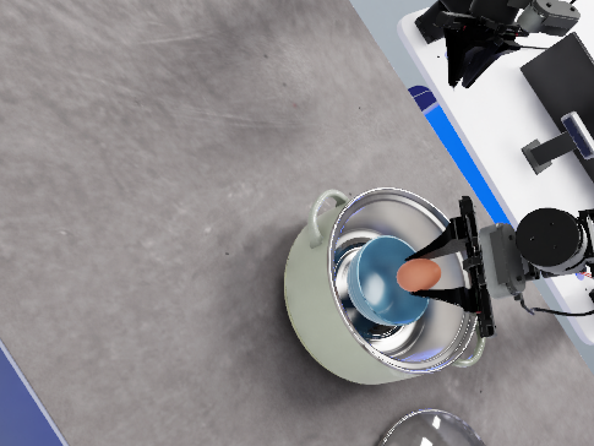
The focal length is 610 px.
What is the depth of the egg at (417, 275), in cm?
74.9
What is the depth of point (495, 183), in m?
1.126
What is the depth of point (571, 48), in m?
1.165
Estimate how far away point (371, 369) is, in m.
0.735
